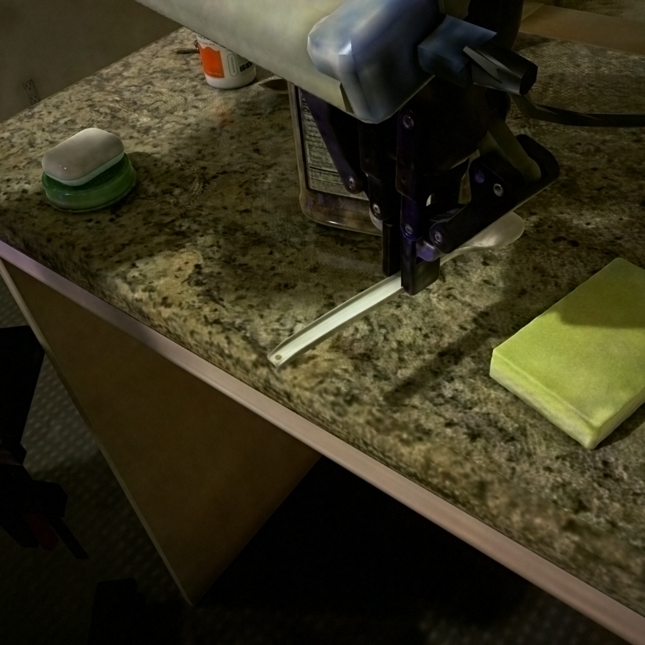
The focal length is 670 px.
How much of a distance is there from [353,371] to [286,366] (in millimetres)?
40

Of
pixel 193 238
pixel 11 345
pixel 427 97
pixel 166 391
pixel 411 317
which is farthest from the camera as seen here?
pixel 166 391

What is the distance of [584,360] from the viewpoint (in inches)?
13.81

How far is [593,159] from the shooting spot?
0.516 metres

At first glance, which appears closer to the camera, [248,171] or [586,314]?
[586,314]

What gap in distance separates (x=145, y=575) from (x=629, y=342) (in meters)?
1.194

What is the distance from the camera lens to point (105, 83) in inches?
26.59

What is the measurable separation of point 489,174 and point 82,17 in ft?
6.593

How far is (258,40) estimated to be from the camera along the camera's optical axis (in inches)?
6.42

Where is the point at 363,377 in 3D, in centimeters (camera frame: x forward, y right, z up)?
(38.3, 2.3, -3.1)

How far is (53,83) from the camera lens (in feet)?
6.316

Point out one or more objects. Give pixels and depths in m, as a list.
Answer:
- yellow sponge (552, 364): 0.350 m
- white rounded case (95, 144): 0.517 m
- white utensil (365, 305): 0.332 m

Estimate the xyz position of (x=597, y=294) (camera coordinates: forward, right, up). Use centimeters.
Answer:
(38.4, 15.8, 1.6)

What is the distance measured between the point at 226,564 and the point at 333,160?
3.758 ft

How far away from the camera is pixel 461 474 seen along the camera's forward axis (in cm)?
33.8

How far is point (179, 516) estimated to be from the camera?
109.8cm

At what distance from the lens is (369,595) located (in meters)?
1.256

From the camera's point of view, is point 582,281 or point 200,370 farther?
point 200,370
